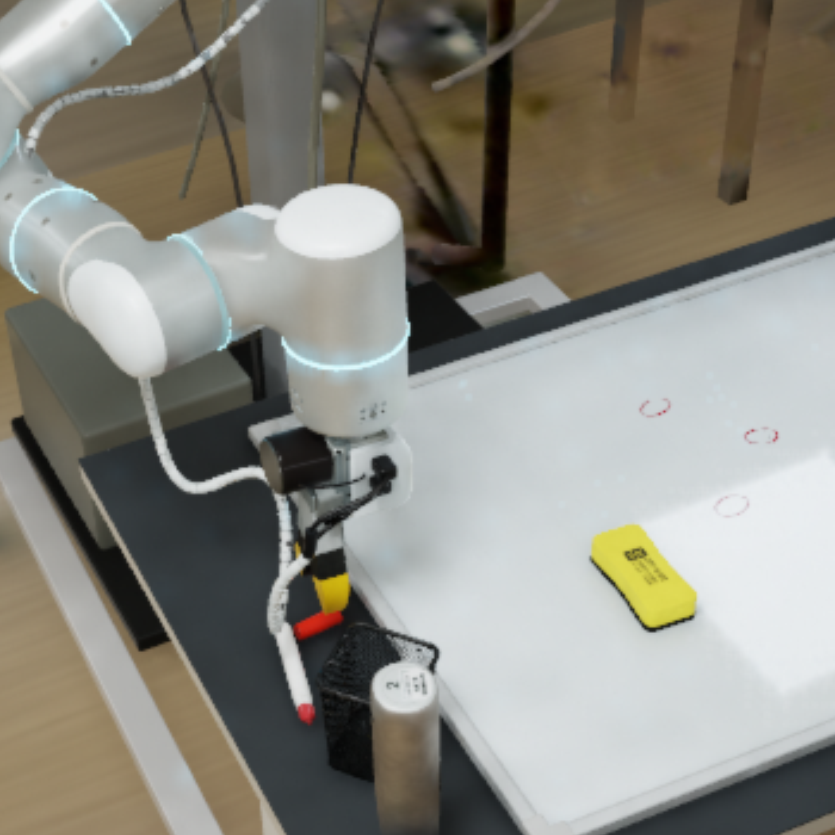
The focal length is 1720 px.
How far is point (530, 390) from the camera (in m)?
1.815
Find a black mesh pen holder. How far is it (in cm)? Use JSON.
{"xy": [347, 757], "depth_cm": 144.1}
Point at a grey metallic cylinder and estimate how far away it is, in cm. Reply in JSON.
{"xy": [404, 714], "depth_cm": 123.8}
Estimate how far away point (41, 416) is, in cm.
280.1
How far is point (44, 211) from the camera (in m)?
1.525
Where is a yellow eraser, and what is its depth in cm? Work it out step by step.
Position in the image: (614, 554)
Edges: (608, 532), (679, 623)
Span in pixels = sqrt((679 - 608)**2 + (623 - 532)**2) = 115 px
Real span ~ 11.1 cm
Depth = focal length * real span / span in pixels = 1720 * 11.1 / 115 = 166.0 cm
